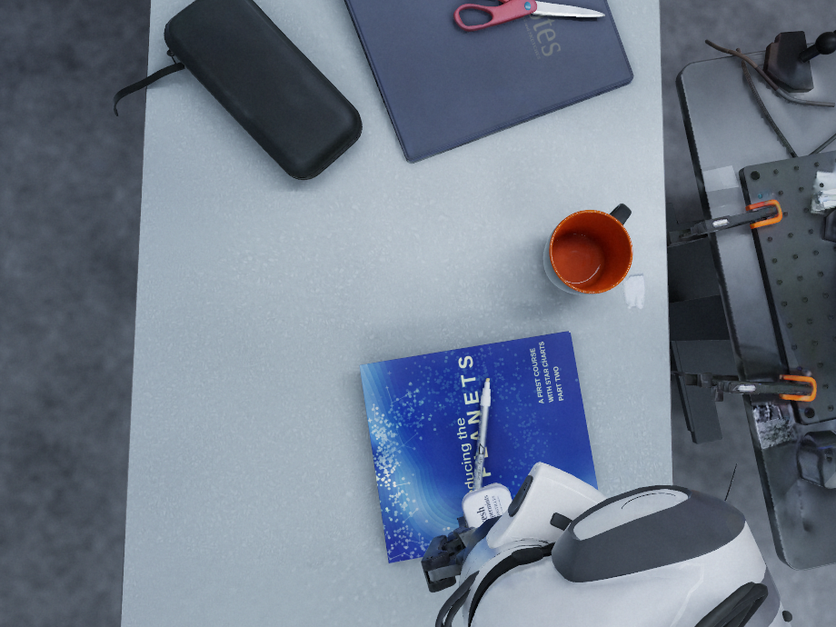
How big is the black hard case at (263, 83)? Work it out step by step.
Physical size: about 22.9 cm
Endpoints: (189, 5), (335, 159)
Apparent size = sqrt((335 - 189)^2 + (159 - 5)^2) = 212 px
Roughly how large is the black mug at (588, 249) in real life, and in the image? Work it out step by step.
Physical size: about 9.2 cm
Endpoints: (543, 252), (632, 248)
Apparent size = sqrt((632 - 543)^2 + (252 - 248)^2) = 89 px
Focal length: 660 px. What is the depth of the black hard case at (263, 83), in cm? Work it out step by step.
Distance = focal length * physical size / apparent size = 660 * 22.9 / 212 = 71.3 cm
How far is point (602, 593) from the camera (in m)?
0.34
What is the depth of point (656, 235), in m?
0.78
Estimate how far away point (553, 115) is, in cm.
78.7
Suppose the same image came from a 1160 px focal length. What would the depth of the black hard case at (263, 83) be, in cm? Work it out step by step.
Distance = focal length * physical size / apparent size = 1160 * 22.9 / 212 = 125.3 cm
